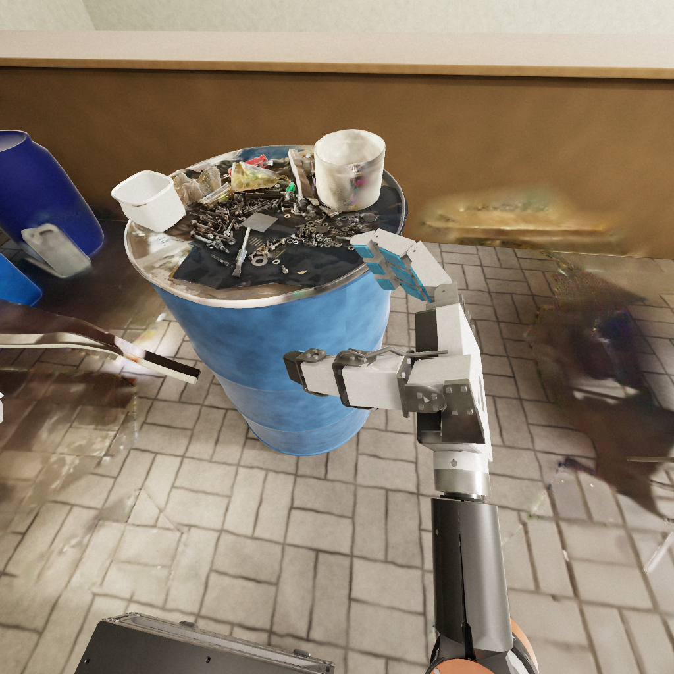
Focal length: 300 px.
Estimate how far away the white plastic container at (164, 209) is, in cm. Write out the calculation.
Real span: about 12.1 cm
Edge pixels: (133, 175), (169, 227)
Span in pixels = sqrt((169 - 133)^2 + (227 - 175)^2) = 63 px
Depth = focal length * real span / span in pixels = 300 * 12.1 / 63 = 57.6 cm
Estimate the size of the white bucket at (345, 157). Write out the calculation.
Real span: about 13.4 cm
Edge pixels: (315, 170), (382, 170)
Span in pixels = 382 - 315 = 67 px
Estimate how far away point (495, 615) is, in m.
0.184
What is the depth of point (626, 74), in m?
1.207
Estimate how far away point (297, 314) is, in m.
0.529
